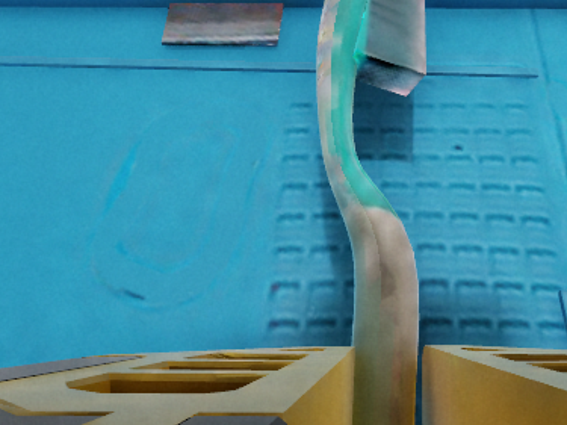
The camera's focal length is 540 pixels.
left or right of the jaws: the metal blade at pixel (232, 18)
Left.
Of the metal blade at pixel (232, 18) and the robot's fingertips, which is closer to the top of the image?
The metal blade at pixel (232, 18).
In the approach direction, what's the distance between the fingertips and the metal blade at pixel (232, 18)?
0.080 m.
